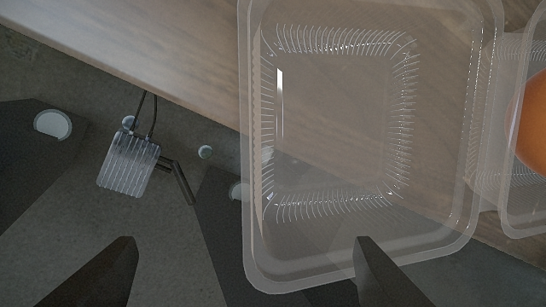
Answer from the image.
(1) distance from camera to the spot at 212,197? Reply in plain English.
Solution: About 891 mm from the camera.
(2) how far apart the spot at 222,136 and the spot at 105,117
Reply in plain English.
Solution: I get 339 mm.
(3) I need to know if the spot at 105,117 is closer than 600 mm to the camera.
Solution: No.
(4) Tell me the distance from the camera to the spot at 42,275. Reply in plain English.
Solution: It's about 947 mm away.
